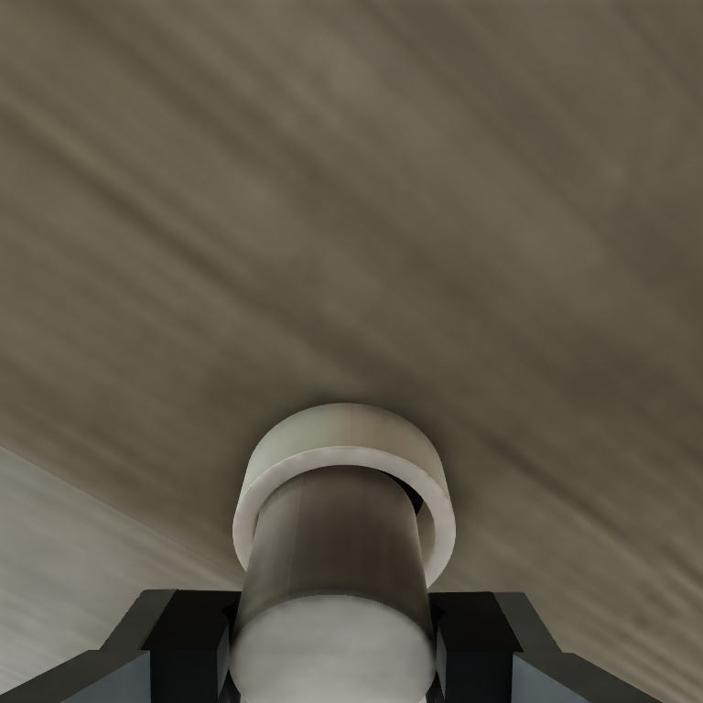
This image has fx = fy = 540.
- What is the distance between the camera and the spot at (512, 65)?
Options: 7.8 cm | 3.9 cm
- 7.8 cm
- What is the distance between the camera and the spot at (484, 186)?
Options: 4.3 cm | 2.2 cm | 8.5 cm
- 8.5 cm
- What is the distance between the camera and the wooden ring at pixel (350, 427)?
Options: 9.4 cm | 4.9 cm
- 9.4 cm
- What is the distance between the camera and the spot at (177, 271)?
Options: 9.1 cm | 14.3 cm
- 9.1 cm
